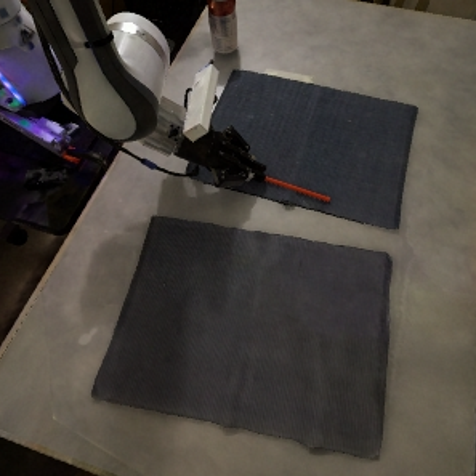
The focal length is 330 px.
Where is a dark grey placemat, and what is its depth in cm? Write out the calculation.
Location: (189, 351)
Edges: (123, 305), (387, 357)
Apparent size = √((387 - 123)² + (357 - 305)²) = 269 px
Real size ≈ 44.5 cm
Distance = focal length × real size / apparent size = 330 × 44.5 / 269 = 54.6 cm
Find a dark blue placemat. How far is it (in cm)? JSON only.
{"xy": [303, 129], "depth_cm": 71.5}
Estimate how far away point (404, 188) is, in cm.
65.5
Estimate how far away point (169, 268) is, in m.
0.590
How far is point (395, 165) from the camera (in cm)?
67.3
